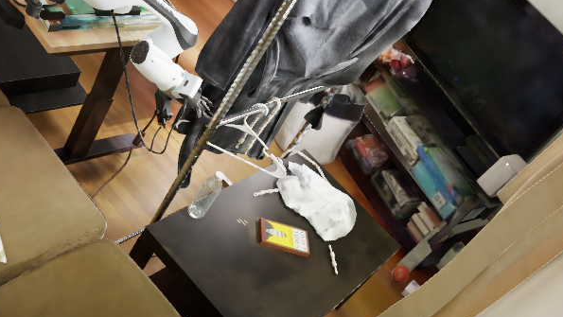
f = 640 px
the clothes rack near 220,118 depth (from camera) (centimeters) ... 177
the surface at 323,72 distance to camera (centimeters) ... 194
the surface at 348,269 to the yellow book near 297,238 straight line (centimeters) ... 23
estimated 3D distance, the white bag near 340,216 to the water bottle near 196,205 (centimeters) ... 58
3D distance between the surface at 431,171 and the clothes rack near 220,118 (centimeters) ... 170
